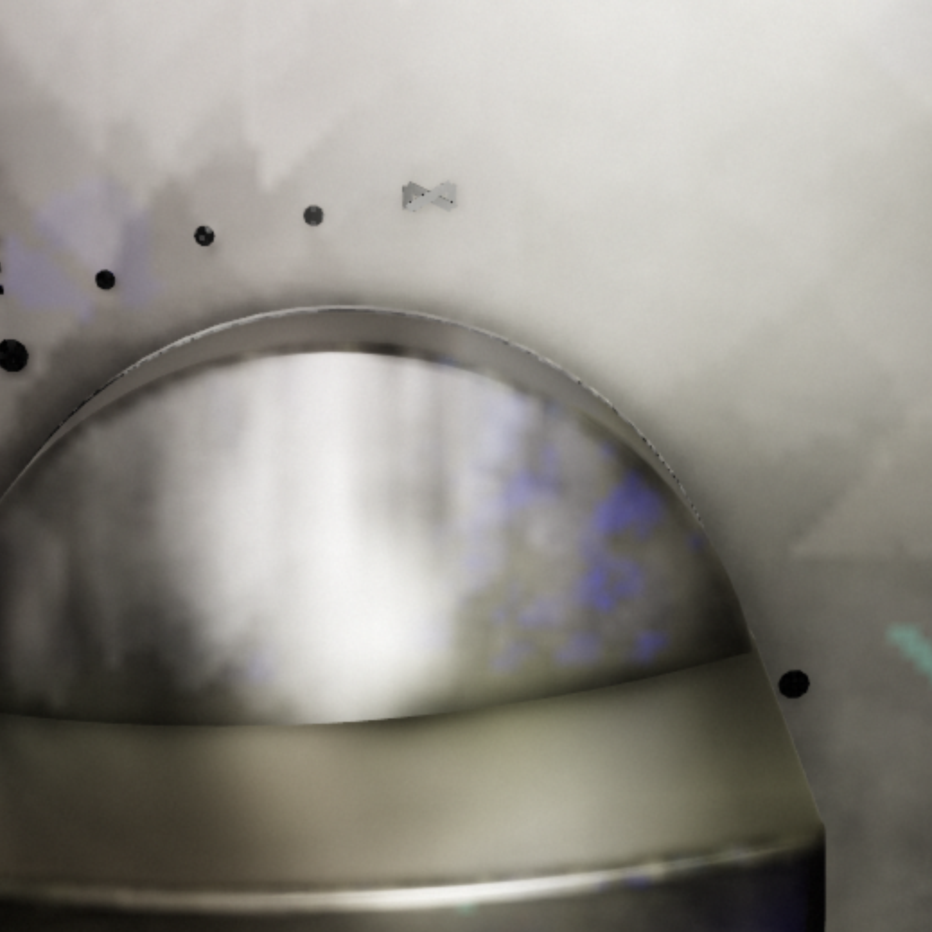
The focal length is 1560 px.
### Need the left-right offset of pixel [658, 376] wrt the fingertips. Give it in mm.
Looks like 20 millimeters right.

### Relative to my fingertips, how far to the side is pixel [785, 144]? Give it in mm.
27 millimeters right, approximately.

### In the wrist camera image, does the gripper need to move up or down to point straight at pixel [658, 376]?
Up, in the camera frame.

### Operator here: in the gripper camera, should I jog up or down to aim at pixel [785, 144]?
Move up in the image.

### What is the distance between the camera and pixel [785, 144]? Give it in mm.
Pixel [785, 144] sits about 94 millimeters away.

